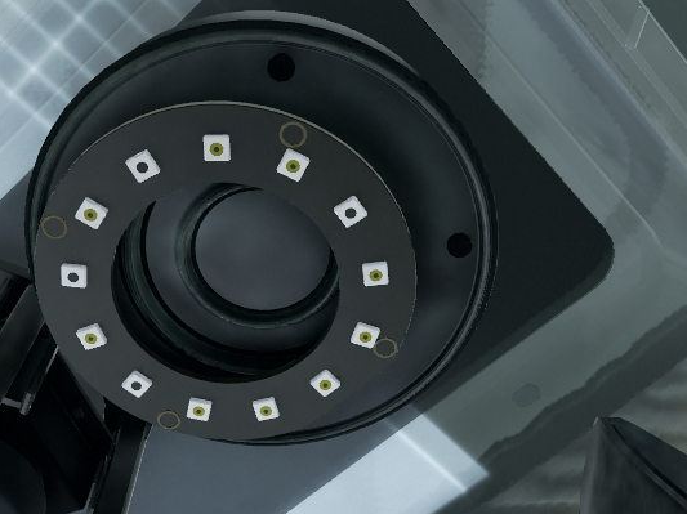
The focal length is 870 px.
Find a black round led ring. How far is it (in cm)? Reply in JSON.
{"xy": [271, 159], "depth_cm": 12.0}
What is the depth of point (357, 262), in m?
0.128
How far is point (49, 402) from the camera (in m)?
0.154
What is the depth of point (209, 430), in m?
0.142
